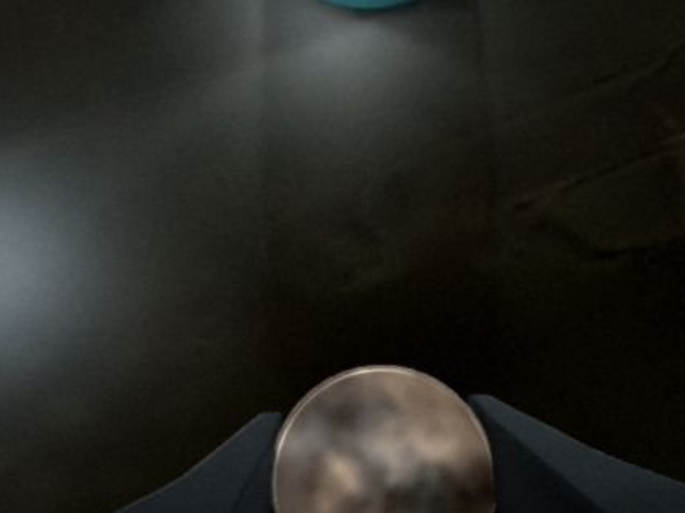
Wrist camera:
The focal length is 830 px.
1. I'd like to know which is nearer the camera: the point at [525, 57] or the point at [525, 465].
Closer: the point at [525, 465]
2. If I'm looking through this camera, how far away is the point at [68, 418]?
Approximately 238 millimetres.
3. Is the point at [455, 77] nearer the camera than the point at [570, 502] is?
No
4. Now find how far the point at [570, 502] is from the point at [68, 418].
Best guess: 197 millimetres.
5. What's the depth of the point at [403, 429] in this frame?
Roughly 96 millimetres.
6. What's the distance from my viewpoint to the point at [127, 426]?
Depth: 238 millimetres.
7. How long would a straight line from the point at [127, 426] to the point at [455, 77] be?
147 millimetres
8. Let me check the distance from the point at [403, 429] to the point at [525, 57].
Estimated: 199 millimetres.
